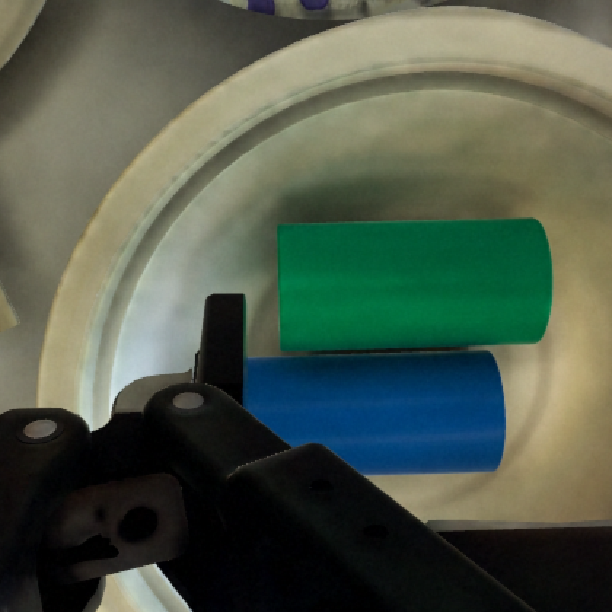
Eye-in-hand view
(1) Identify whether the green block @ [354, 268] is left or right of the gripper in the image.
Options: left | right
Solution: left
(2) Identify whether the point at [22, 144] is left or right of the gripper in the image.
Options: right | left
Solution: left
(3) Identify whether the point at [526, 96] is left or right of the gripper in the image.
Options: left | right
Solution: right
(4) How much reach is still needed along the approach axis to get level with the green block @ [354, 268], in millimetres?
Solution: 22 millimetres
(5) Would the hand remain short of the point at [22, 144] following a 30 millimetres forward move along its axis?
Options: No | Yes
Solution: Yes
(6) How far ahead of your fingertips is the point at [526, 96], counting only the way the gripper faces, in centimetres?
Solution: 1.6 centimetres
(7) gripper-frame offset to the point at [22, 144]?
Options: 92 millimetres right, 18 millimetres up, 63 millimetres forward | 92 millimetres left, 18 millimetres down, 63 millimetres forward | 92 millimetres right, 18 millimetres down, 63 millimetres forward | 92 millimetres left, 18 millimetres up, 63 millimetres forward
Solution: 92 millimetres left, 18 millimetres up, 63 millimetres forward
